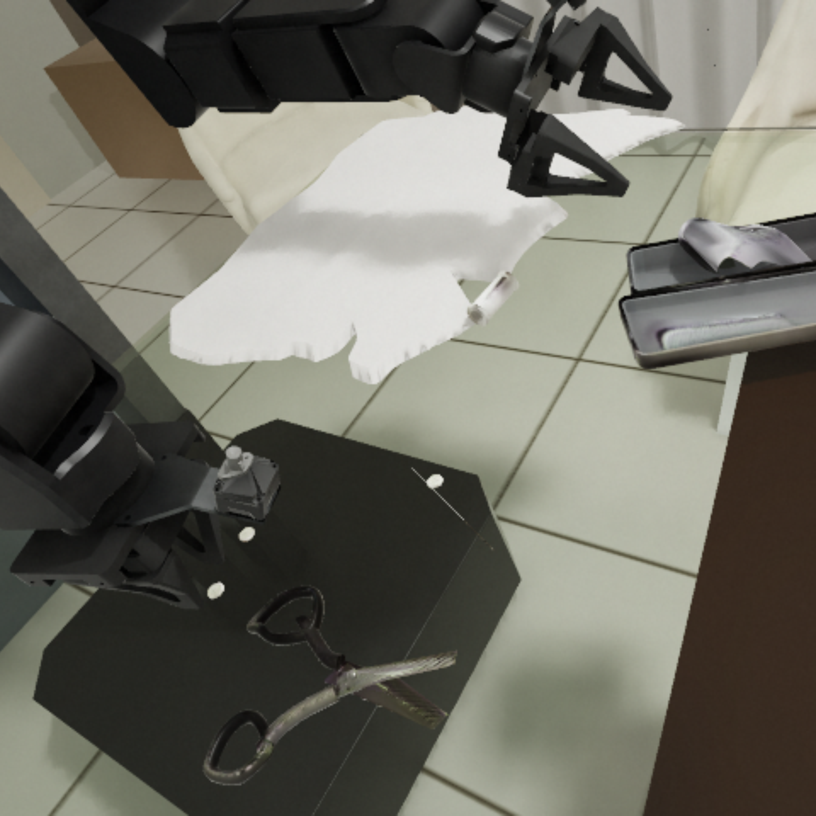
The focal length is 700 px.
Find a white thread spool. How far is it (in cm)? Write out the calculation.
Pixel: (476, 311)
Edge pixels: (472, 321), (514, 275)
Apparent span = √((514 − 472)² + (321 − 275)²) = 62 px
Real span ≈ 5.4 cm
Distance from the camera = focal length × real span ÷ apparent span = 700 × 5.4 ÷ 62 = 61.0 cm
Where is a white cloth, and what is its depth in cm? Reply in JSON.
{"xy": [400, 262], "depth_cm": 66.9}
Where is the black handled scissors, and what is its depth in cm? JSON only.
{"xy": [391, 696], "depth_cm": 38.0}
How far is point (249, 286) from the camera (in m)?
0.703
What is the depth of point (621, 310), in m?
0.515
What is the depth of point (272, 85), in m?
0.620
